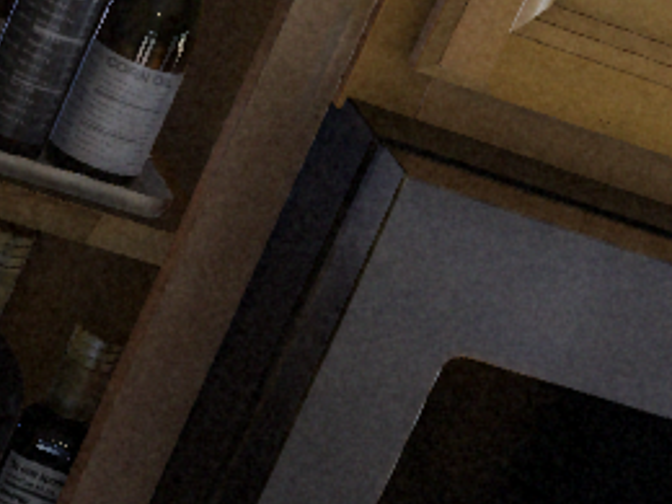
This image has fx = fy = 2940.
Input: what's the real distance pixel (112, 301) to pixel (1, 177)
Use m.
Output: 0.2 m
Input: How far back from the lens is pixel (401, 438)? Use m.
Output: 1.5 m
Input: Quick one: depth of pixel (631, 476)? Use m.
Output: 1.5 m
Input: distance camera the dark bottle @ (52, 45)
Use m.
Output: 1.5 m
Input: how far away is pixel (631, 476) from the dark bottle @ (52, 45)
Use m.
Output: 0.4 m
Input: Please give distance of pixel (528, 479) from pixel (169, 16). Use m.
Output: 0.3 m
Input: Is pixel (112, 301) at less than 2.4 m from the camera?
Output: Yes
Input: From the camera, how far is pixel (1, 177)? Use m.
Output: 1.5 m
